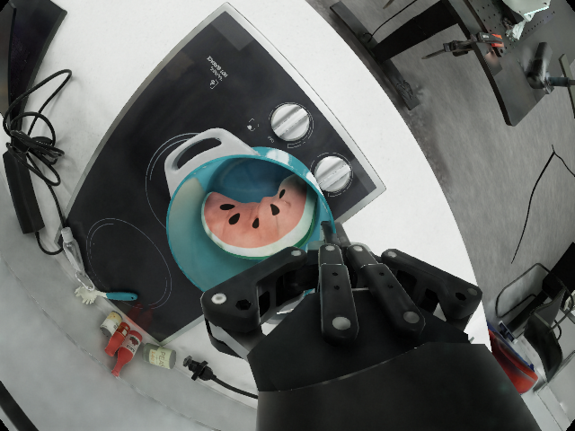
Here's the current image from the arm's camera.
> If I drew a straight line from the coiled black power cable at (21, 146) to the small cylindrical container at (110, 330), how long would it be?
352 mm
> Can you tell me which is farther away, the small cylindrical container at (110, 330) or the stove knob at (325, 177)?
the small cylindrical container
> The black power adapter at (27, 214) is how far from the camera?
262 mm
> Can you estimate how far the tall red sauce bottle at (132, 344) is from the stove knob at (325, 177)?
459 mm
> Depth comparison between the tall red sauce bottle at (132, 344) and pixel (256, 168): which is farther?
the tall red sauce bottle at (132, 344)
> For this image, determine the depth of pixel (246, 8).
204 mm
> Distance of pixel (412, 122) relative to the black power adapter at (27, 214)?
1454 mm
